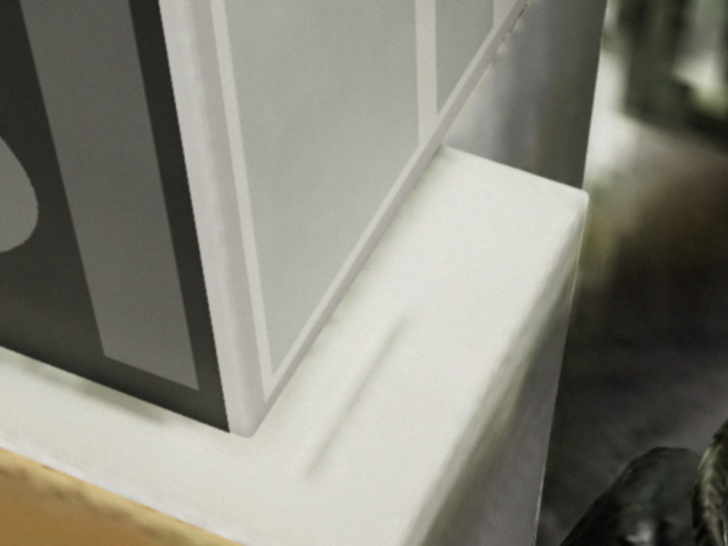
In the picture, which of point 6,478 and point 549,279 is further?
point 549,279

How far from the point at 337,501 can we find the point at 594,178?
89 mm

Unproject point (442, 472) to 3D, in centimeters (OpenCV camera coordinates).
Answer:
(1.2, 3.0, 26.2)

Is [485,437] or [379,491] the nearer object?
[379,491]

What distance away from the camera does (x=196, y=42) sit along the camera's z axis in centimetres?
20.6

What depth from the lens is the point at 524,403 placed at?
0.310 meters

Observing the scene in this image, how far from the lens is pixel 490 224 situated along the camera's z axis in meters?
0.297

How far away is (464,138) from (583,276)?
35 millimetres

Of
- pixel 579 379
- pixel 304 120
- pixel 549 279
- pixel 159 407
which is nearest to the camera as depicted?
pixel 304 120

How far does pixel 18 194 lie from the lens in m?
0.242

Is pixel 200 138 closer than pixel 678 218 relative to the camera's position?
Yes

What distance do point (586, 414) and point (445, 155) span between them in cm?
7.5

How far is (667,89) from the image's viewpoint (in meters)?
0.291

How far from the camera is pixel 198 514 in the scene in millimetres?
253

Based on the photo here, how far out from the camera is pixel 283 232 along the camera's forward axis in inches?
9.84

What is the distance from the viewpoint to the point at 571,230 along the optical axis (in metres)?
0.298

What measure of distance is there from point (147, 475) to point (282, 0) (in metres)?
0.076

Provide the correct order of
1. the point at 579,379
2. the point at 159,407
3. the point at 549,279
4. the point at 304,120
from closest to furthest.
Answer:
the point at 304,120, the point at 159,407, the point at 549,279, the point at 579,379

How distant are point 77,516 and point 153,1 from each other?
9.5cm

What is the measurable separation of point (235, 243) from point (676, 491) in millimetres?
114

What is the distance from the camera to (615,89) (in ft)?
0.974

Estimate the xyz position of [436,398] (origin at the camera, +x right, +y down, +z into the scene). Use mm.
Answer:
(11, 20, 270)

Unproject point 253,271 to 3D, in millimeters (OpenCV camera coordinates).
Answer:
(-16, 0, 243)
